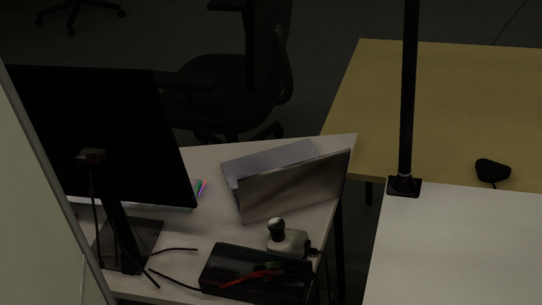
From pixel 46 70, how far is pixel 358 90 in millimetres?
1006

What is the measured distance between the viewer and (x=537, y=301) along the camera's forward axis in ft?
3.576

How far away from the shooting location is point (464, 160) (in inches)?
59.05

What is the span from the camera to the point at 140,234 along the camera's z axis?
1.382m

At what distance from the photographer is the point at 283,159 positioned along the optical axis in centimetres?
151.2

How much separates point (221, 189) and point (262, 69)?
690 mm

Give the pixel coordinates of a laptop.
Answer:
(298,186)

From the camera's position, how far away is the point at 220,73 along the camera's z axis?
2.390m

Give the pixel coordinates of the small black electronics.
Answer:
[491,175]

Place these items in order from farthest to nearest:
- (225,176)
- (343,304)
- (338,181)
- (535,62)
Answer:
(343,304) → (535,62) → (225,176) → (338,181)

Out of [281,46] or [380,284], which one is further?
[281,46]

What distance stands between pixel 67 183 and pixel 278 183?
47.4 centimetres

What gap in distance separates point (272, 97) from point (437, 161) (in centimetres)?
86.3

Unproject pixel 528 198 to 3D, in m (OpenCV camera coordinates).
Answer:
(0.571, 0.103, 1.292)

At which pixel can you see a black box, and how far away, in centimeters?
(238, 267), 122.1 centimeters

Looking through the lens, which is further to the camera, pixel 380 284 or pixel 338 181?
pixel 338 181

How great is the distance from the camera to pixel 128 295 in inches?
49.73

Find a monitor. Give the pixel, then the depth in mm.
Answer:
(103, 110), 1099 mm

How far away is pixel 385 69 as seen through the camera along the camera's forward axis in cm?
187.2

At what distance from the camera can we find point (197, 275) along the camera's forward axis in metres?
1.275

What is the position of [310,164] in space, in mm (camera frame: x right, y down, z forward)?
(83, 26, 1227)
